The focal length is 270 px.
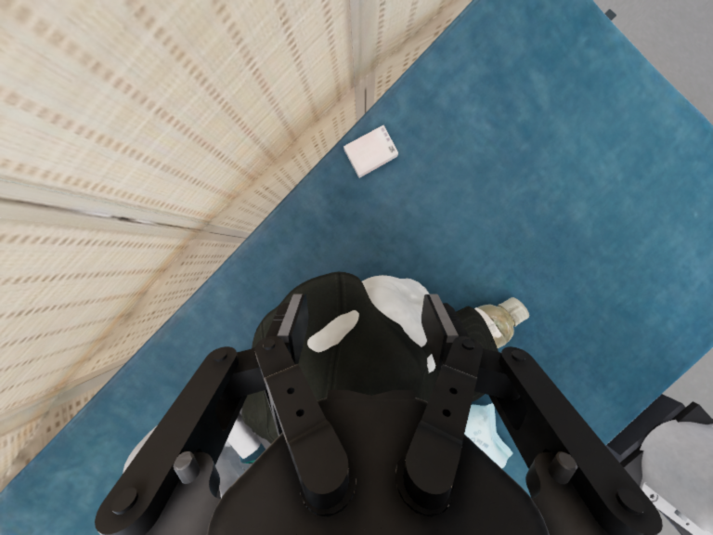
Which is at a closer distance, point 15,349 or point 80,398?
point 15,349

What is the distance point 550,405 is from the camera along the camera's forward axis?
9.0 centimetres

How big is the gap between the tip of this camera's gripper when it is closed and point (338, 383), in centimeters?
5.4

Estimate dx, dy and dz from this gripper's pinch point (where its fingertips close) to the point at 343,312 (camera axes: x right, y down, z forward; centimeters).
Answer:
(-1.6, 1.3, 5.8)

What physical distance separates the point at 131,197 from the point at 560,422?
58.1 centimetres

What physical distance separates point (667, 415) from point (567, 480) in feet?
2.155

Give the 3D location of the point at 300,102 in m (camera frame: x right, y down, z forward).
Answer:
(-0.106, -0.312, 0.510)

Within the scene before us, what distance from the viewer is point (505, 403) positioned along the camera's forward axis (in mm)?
112

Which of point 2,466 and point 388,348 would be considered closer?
point 388,348

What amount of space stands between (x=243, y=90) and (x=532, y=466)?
50.6cm

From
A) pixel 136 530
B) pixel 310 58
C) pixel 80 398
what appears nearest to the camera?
pixel 136 530

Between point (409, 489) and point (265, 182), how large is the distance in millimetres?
734

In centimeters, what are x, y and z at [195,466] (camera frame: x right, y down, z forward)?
(-4.6, 5.7, 7.7)

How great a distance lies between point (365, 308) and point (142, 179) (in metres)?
0.437

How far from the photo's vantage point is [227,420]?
106 mm

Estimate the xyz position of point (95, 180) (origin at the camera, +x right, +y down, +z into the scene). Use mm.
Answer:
(-358, -119, 369)

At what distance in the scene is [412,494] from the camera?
0.218ft

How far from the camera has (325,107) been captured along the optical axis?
57.7cm

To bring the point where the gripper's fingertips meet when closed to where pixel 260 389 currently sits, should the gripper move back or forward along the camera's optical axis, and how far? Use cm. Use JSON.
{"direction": "back", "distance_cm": 4.4}

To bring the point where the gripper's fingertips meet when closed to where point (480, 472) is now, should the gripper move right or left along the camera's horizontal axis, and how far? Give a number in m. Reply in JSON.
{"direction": "right", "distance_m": 0.029}

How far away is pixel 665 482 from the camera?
436 millimetres

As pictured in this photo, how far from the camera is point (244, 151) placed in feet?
1.743

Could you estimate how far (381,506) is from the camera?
67 mm

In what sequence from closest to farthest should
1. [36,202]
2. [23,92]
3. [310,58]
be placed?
[23,92], [36,202], [310,58]

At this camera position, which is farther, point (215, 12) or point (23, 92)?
point (215, 12)

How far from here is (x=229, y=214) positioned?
2.377 ft

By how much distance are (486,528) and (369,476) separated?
2.9 cm
